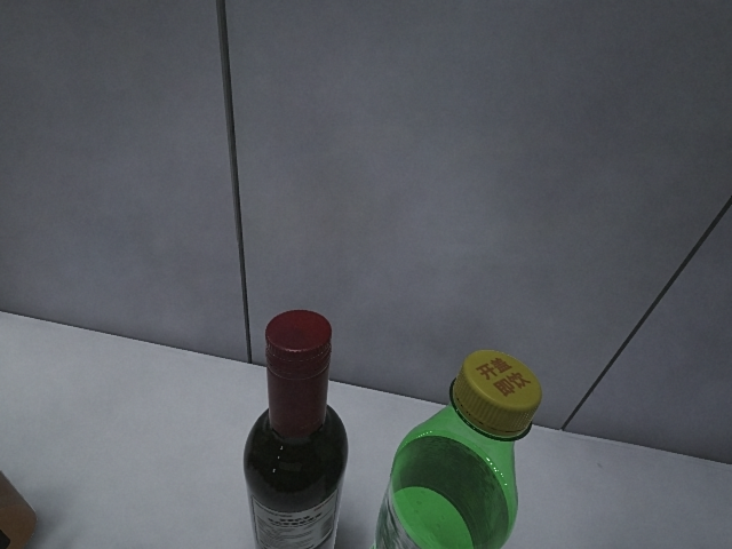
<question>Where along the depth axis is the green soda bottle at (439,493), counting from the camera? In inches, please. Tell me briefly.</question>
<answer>That's 5.3 inches.</answer>
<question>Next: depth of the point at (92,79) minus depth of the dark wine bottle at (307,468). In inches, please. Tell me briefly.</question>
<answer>4.5 inches farther.</answer>
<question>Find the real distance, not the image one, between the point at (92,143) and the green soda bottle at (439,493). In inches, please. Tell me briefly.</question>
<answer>Somewhere around 15.9 inches.</answer>
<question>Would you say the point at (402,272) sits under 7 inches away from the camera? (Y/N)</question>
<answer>N.</answer>
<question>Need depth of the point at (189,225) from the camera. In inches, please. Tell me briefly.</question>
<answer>13.1 inches from the camera.</answer>
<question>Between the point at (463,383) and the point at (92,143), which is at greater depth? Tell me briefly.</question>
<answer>The point at (92,143) is the more distant one.</answer>
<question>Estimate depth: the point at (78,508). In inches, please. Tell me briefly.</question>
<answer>The depth is 10.6 inches.</answer>
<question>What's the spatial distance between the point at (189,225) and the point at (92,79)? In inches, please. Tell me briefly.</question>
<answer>Roughly 5.6 inches in a straight line.</answer>
